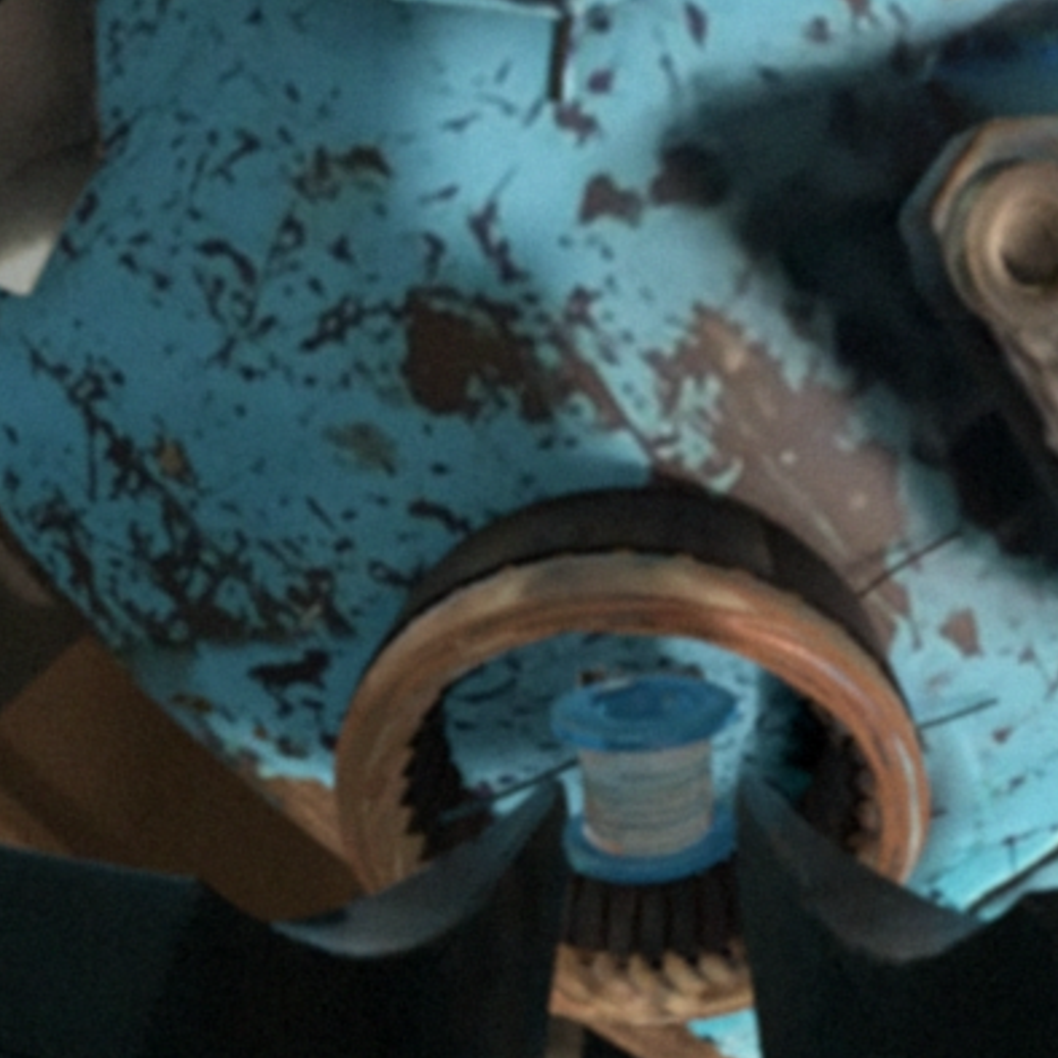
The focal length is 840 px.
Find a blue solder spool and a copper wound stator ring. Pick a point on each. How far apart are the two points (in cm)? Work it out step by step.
Blue solder spool: at (661, 782), depth: about 12.9 cm
Copper wound stator ring: at (863, 785), depth: about 13.6 cm
Gap in the image plane: about 3.4 cm
Depth gap = 13.6 - 12.9 = 0.7 cm
Straight-line distance = sqrt(gap in the image plane^2 + depth gap^2) = sqrt(3.4^2 + 0.7^2) = 3.5 cm
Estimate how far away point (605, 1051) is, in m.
0.598
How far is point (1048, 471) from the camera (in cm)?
8.6
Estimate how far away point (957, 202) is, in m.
0.073
